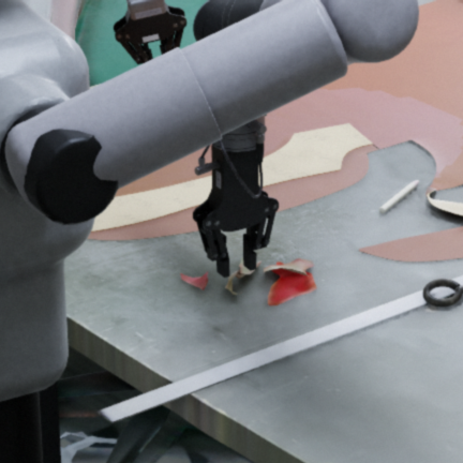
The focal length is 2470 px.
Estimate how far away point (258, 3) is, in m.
2.330
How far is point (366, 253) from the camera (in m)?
2.731
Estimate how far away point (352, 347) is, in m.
2.540
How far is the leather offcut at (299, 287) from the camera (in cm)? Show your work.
Actual span ≈ 5.1 cm
Edge pixels: (271, 287), (317, 287)
Apparent span = 317 − 271 = 46 px
Depth = focal length × actual span / apparent span = 2470 × 5.1 / 46 = 273.8 cm
